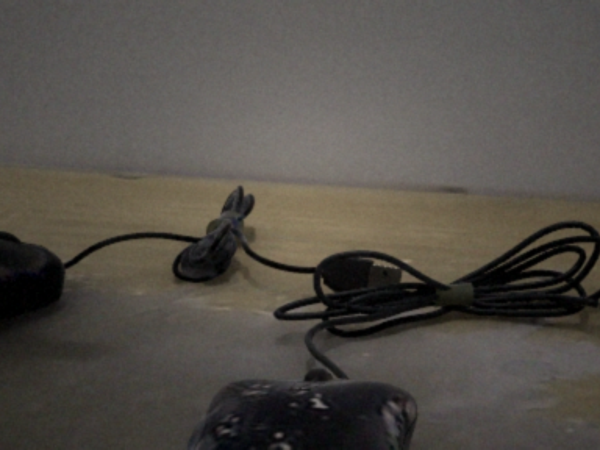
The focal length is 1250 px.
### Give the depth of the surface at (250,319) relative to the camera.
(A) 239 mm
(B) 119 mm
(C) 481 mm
(C) 481 mm

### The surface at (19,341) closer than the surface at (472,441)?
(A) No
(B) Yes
(A) No

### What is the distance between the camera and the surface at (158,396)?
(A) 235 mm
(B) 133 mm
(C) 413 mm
(C) 413 mm

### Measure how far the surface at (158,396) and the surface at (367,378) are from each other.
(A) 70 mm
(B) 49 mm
(A) 70 mm

